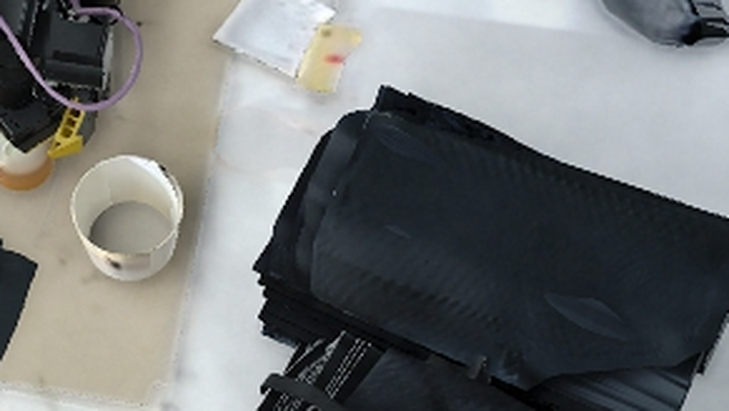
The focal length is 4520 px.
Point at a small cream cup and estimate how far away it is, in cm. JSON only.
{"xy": [129, 246], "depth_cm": 464.8}
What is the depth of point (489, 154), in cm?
448.1
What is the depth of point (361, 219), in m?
4.449
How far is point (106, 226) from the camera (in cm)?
465.9
